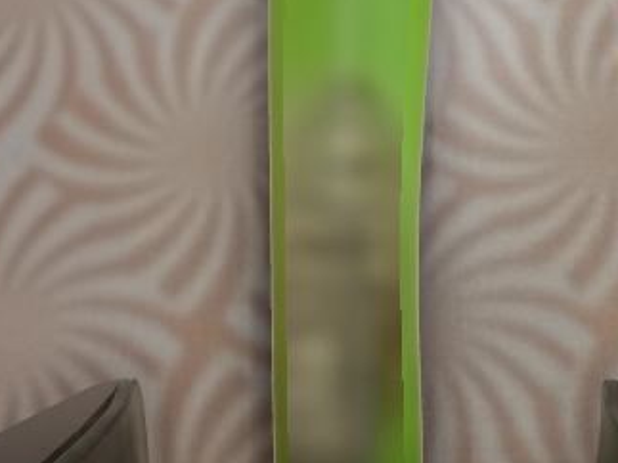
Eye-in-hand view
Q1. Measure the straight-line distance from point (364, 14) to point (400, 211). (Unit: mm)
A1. Close to 17 mm.

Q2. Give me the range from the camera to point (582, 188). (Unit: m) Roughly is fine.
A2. Roughly 0.12 m.

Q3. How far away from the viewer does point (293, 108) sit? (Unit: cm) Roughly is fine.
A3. About 12 cm.

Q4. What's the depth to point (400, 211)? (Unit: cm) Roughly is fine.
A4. Approximately 11 cm.

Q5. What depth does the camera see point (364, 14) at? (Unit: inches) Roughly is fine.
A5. 5 in, roughly.

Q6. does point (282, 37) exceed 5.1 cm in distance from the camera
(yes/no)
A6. yes

